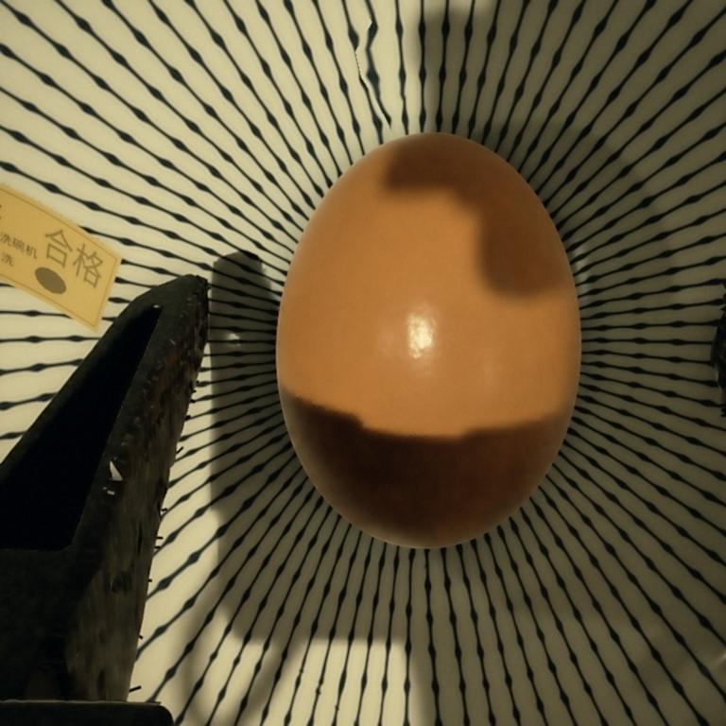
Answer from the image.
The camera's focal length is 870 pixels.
Prompt: depth of the brown egg seen at (379, 293)
Measure in cm.
Response: about 10.1 cm

Prompt: Distance, the brown egg seen at (379, 293) to the surface at (370, 723)? Measure in cm.
Response: about 9.3 cm

Prompt: If you measured from the camera, would the surface at (370, 723) or the surface at (363, 332) be closer?
Response: the surface at (363, 332)

Prompt: Work out which of the surface at (316, 2) and the surface at (709, 571) is closer to the camera.
Response: the surface at (316, 2)

